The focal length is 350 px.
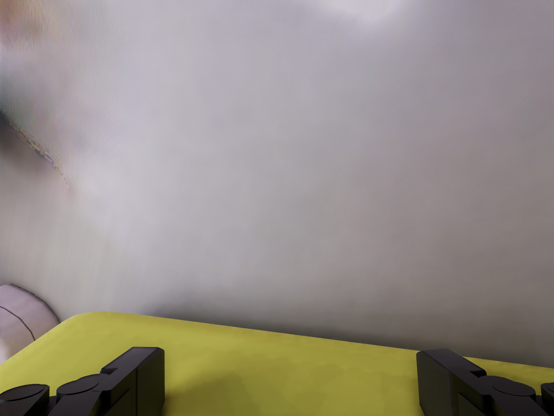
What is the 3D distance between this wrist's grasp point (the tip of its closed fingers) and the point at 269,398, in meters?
0.009

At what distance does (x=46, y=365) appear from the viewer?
0.11 metres

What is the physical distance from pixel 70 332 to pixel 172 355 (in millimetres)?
44

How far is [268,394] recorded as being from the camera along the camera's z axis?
10.1 centimetres

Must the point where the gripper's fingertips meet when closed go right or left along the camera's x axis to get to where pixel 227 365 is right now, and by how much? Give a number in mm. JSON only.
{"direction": "left", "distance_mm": 20}

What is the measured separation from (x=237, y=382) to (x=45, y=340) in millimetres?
75

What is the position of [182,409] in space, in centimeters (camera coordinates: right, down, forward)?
(-2.6, 5.5, 9.5)

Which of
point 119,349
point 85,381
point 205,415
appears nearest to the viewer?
point 85,381

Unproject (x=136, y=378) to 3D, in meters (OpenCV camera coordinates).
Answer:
(-0.032, 0.038, 0.079)

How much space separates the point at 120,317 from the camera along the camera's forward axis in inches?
5.53

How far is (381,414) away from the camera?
9.4 centimetres

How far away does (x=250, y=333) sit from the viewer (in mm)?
130

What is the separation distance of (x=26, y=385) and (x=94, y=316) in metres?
0.08

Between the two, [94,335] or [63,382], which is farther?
[94,335]

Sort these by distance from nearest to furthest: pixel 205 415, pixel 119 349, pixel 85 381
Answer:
1. pixel 85 381
2. pixel 205 415
3. pixel 119 349

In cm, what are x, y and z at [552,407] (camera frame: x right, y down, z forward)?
(5.1, 3.7, 6.5)

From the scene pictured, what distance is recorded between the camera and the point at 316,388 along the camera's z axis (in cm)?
10.3

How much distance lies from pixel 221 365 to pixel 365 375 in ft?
0.15

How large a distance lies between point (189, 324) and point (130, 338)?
21mm

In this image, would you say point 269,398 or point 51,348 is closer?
point 269,398

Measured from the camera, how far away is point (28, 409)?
60 millimetres

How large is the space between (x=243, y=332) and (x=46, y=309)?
13.1cm

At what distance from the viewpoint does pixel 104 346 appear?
0.400 feet

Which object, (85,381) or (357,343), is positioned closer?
(85,381)

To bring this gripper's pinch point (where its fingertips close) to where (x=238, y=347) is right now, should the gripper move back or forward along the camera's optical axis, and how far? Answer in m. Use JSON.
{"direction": "forward", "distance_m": 0.024}

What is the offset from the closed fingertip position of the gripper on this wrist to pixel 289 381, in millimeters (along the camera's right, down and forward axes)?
(0, 5, 8)

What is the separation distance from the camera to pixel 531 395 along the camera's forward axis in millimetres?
65
